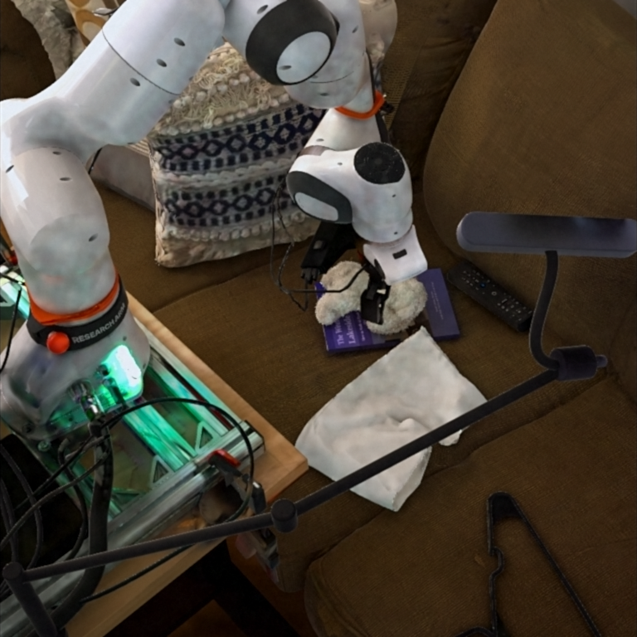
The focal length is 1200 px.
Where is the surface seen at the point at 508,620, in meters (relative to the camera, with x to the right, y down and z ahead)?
(0.268, 0.426, 1.686)

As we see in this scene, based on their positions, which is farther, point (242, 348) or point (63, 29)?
point (63, 29)

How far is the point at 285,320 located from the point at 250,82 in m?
0.414

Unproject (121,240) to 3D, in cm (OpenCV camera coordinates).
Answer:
(-36.1, -14.2, 219.2)

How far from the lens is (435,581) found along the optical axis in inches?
68.09

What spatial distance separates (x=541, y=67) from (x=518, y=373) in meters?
0.497

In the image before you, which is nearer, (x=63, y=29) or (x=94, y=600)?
(x=94, y=600)

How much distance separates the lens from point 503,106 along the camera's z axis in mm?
1953

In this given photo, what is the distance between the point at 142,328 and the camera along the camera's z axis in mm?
1694

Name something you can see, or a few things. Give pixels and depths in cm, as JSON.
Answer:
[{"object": "remote control", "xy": [502, 297], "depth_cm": 206.4}, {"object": "black clothes hanger", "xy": [497, 508], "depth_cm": 179.6}]

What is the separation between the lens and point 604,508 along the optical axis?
1.800m

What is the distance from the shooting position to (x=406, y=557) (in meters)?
1.755

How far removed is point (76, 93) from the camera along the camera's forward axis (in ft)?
4.254

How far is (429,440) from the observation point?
1.162 m

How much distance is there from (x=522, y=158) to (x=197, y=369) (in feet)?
2.127

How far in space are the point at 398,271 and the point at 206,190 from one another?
456 millimetres

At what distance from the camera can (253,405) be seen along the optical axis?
1931 millimetres

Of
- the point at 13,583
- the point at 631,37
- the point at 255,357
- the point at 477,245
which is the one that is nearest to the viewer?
the point at 477,245
